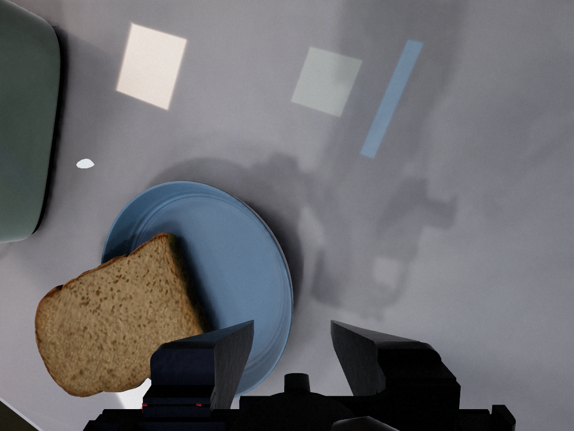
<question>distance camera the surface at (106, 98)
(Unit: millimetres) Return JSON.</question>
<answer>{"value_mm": 307}</answer>
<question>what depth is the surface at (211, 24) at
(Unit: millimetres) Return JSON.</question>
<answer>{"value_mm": 261}</answer>
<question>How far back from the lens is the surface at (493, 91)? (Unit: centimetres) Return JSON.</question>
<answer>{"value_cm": 19.9}</answer>
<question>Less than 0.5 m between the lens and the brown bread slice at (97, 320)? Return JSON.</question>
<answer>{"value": true}</answer>
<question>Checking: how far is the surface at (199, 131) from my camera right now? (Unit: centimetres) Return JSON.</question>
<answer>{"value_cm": 27.4}</answer>
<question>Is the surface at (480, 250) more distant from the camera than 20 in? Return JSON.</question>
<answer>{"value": false}</answer>
